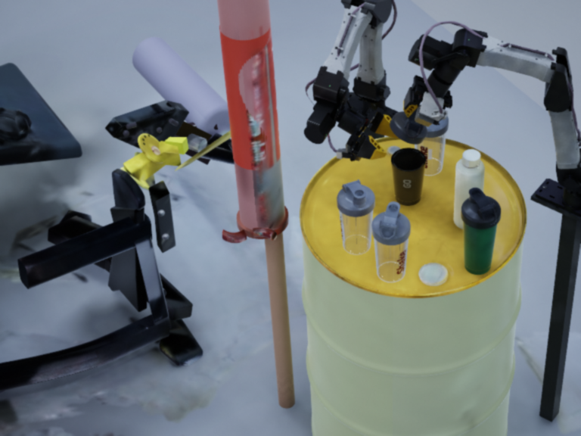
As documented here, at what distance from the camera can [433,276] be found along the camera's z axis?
12.471 ft

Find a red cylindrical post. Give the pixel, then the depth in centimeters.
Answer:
[247,51], 362.8 centimeters

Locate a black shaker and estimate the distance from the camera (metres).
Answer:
(411, 164), 3.983 metres

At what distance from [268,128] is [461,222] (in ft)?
1.783

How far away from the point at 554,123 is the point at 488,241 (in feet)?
1.081

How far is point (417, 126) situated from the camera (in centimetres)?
378.8

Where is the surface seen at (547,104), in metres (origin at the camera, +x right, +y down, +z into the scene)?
(0.610, -0.269, 3.678)

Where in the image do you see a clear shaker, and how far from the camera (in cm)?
(354, 230), 380.2 cm

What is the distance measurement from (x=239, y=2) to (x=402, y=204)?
0.765m

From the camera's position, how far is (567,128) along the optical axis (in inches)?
147.55

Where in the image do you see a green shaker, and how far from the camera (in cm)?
[478,244], 372.3 cm

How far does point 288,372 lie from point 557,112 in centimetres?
126.5

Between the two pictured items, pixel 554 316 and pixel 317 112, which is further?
pixel 554 316

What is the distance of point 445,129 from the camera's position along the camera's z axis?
395.3 centimetres

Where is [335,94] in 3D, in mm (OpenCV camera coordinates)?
(112, -305, 3839)

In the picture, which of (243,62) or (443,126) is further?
(443,126)

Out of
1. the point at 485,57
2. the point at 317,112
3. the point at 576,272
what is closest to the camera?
the point at 485,57

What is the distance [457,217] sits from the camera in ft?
12.805

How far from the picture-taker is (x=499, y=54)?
3.623m

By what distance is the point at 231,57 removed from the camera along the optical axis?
3656 mm

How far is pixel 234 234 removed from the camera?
4.034 metres
